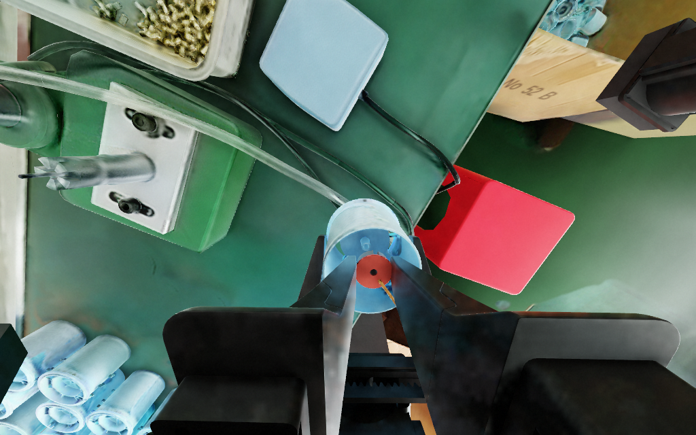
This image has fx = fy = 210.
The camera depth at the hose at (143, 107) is 143 mm.
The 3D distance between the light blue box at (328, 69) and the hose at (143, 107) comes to 134 mm.
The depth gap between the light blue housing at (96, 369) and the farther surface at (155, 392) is 42 mm.
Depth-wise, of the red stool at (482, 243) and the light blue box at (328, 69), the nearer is the light blue box.
